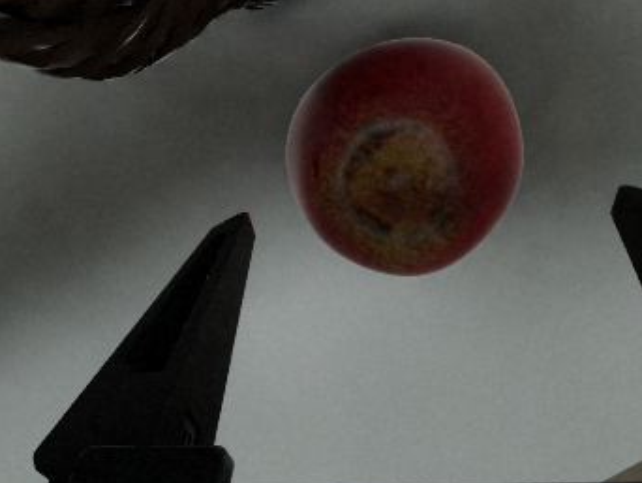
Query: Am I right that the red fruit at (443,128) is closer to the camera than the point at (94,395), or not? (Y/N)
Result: N
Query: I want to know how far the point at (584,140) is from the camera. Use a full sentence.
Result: As far as I can tell, the point at (584,140) is 179 millimeters from the camera.
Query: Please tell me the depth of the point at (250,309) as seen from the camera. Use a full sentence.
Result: From the lens, the point at (250,309) is about 219 millimeters away.
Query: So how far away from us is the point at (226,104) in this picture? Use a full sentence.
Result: The point at (226,104) has a depth from the camera of 196 millimeters.
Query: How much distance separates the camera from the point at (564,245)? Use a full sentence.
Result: In this image, the depth of the point at (564,245) is roughly 191 millimeters.
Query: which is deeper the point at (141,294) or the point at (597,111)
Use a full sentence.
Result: Of the point at (141,294) and the point at (597,111), the more remote from the camera is the point at (141,294).
